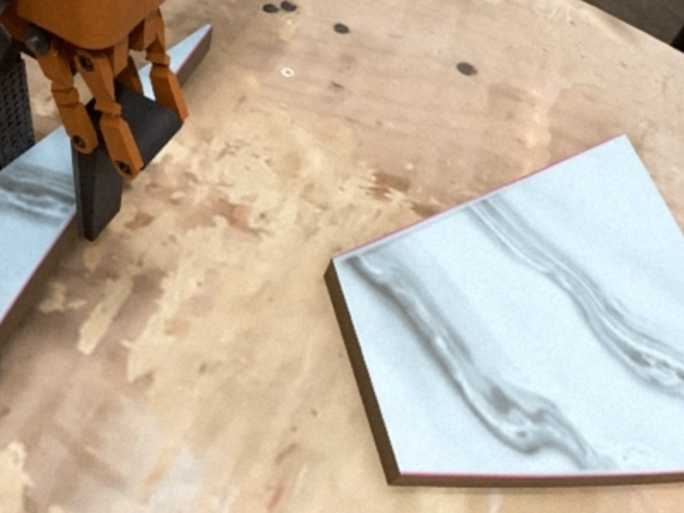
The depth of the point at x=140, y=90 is 0.245 meters.
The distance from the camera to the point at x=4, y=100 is 0.257 meters.
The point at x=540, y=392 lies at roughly 0.309 meters from the camera.
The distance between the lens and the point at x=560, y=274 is 0.348 meters.
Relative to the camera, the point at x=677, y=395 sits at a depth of 0.327 meters.
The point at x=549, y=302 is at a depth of 0.337 meters.
